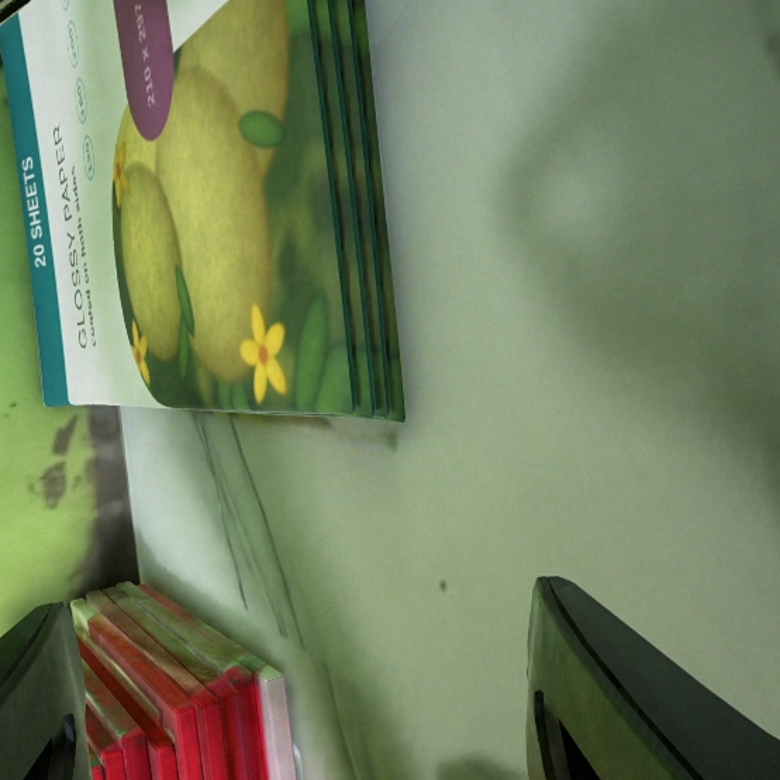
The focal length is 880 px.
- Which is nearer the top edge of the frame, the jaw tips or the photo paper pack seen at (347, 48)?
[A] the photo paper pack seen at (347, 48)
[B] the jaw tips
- [A] the photo paper pack seen at (347, 48)
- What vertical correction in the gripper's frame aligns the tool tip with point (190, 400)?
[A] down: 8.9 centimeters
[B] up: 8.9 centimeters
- [A] down: 8.9 centimeters
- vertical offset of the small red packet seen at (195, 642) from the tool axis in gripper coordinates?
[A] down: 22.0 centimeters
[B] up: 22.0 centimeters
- [A] down: 22.0 centimeters
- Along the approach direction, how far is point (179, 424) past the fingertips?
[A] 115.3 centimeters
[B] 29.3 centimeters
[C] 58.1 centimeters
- [B] 29.3 centimeters
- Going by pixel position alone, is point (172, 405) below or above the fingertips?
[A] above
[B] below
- [A] above
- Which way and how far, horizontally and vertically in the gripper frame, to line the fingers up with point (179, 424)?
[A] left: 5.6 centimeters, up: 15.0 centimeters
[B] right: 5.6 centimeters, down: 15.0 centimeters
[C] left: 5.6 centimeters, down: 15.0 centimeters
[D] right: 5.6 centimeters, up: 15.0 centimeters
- [C] left: 5.6 centimeters, down: 15.0 centimeters
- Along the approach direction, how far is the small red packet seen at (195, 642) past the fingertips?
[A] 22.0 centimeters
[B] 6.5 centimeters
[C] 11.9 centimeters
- [A] 22.0 centimeters
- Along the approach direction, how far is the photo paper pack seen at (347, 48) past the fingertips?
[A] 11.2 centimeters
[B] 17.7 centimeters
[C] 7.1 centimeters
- [B] 17.7 centimeters
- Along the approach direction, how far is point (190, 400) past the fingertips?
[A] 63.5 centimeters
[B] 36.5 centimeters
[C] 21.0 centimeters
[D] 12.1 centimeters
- [C] 21.0 centimeters
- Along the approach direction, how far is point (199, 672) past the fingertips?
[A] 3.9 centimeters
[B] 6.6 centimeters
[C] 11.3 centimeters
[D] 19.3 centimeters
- [D] 19.3 centimeters
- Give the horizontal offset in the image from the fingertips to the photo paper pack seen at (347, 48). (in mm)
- Right: 16 millimeters.
